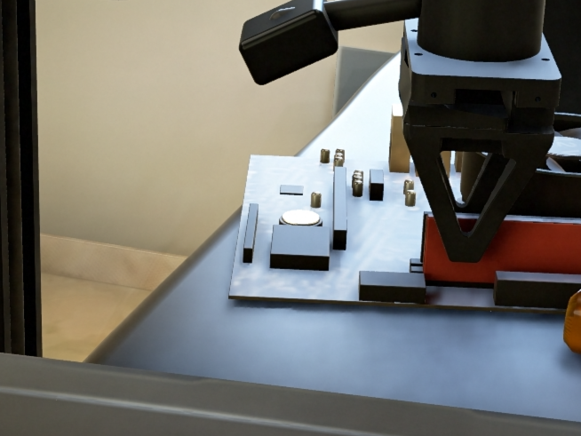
Query: is the point at (x=134, y=401) closer than 1.1 metres to the camera
(yes/no)
Result: Yes
Query: Report the depth value at the point at (x=443, y=115). Answer in m. Leave out the unit.
Result: 0.724
Query: What's the z-distance of the point at (x=409, y=125) from the camera? Answer in m. Leave out the unit.
Result: 0.726
Query: Give an estimate of the distance between the point at (x=409, y=125) and the point at (x=443, y=115). Answer in m. Leave out the unit.
Result: 0.016
Query: Under 2 metres from the camera, the point at (x=452, y=300)? (yes/no)
Result: Yes
Query: Tell me the distance from the viewpoint to the point at (x=450, y=55). Answer in m. Leave out the unit.
Result: 0.728
Query: Distance of the point at (x=445, y=68) from the lens? Answer in m. Leave out the unit.
Result: 0.713
